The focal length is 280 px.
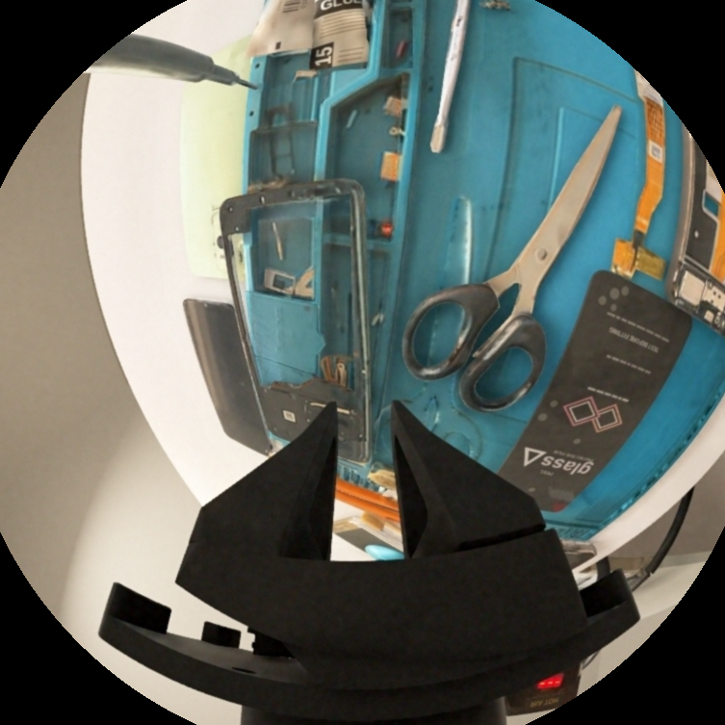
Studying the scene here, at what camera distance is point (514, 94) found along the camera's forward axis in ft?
0.190

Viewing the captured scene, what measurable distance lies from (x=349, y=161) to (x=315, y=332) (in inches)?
3.37

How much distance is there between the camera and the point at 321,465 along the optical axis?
0.073m

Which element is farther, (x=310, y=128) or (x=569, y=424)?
(x=569, y=424)

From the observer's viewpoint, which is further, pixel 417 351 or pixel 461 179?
pixel 417 351

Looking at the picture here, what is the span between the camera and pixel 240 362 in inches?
7.61

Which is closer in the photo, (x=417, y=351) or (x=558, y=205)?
(x=558, y=205)

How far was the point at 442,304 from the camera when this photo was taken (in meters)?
0.118

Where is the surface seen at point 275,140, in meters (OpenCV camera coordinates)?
(-0.042, -0.107, 0.098)

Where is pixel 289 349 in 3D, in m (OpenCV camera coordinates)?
(-0.042, -0.008, 0.153)

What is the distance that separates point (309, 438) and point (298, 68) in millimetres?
160

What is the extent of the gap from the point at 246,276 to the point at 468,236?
0.115 meters

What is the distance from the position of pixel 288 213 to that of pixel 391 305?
0.223 feet

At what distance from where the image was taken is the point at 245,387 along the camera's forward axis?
20.7 centimetres

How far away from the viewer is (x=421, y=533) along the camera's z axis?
0.082 metres

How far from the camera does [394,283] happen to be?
11.7cm

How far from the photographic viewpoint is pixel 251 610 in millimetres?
29
